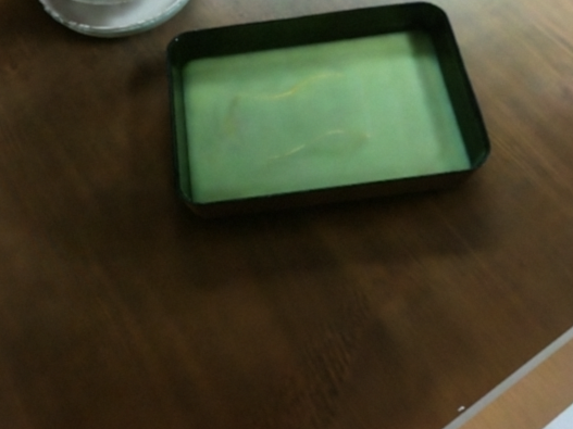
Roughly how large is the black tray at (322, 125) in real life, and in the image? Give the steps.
True size ≈ 27.2 cm
Opposite edges: (170, 128), (472, 88)
Apparent size = √((472 - 170)² + (128 - 88)²) = 305 px
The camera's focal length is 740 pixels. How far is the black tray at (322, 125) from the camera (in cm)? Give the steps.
Depth = focal length × true size / apparent size = 740 × 27.2 / 305 = 66.0 cm
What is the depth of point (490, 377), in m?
0.56
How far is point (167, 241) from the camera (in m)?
0.64
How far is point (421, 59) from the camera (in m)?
0.71
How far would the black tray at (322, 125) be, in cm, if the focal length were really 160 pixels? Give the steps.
Depth = focal length × true size / apparent size = 160 × 27.2 / 305 = 14.3 cm
